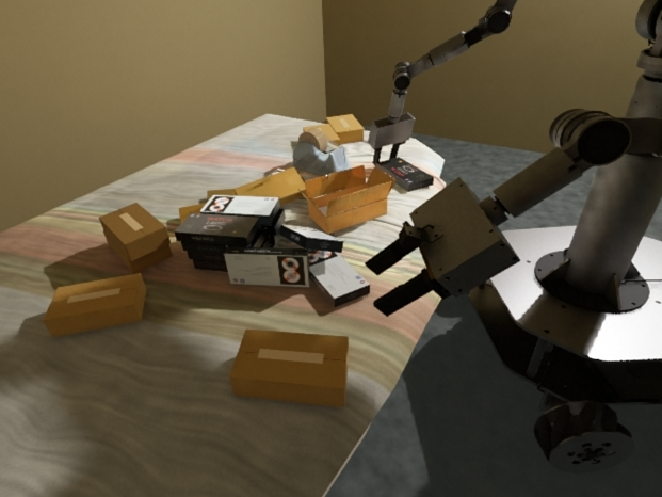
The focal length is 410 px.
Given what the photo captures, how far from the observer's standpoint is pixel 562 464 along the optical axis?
3.458 ft

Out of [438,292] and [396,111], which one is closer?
[438,292]

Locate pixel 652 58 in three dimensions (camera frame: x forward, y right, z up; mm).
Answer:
(865, 593, 359)

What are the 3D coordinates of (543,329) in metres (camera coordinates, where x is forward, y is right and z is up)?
(1.059, 0.490, -0.191)

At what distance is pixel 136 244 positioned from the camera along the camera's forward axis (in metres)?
0.993

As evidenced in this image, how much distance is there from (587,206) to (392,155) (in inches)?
25.14

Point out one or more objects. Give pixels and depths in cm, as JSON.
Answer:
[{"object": "watch box", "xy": [269, 266], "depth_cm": 96.2}, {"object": "open cardboard box", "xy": [369, 191], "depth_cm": 116.4}, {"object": "black smartwatch box", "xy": [399, 166], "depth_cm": 145.5}, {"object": "sealed brown cardboard box", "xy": [285, 356], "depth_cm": 74.7}]

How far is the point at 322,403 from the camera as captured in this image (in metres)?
0.725

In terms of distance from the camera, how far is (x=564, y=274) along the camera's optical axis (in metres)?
1.180

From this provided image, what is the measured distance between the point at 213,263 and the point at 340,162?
2.171ft

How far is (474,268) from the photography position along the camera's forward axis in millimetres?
495

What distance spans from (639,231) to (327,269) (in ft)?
2.321

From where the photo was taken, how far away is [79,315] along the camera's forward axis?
2.775ft

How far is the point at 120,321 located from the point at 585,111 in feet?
3.002

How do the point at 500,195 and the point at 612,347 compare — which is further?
the point at 612,347

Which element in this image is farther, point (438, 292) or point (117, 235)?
point (117, 235)

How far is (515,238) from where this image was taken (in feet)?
4.500

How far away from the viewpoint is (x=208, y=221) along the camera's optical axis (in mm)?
1037
